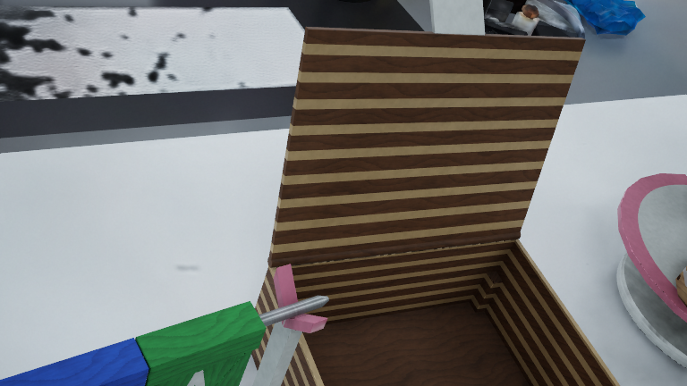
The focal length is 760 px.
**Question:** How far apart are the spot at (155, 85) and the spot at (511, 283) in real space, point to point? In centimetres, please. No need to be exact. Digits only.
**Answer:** 154

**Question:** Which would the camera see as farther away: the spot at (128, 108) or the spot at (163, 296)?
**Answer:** spot at (128, 108)

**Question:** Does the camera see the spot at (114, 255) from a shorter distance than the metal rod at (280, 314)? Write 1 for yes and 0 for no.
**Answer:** 0

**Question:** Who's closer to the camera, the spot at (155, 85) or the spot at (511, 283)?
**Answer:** spot at (511, 283)

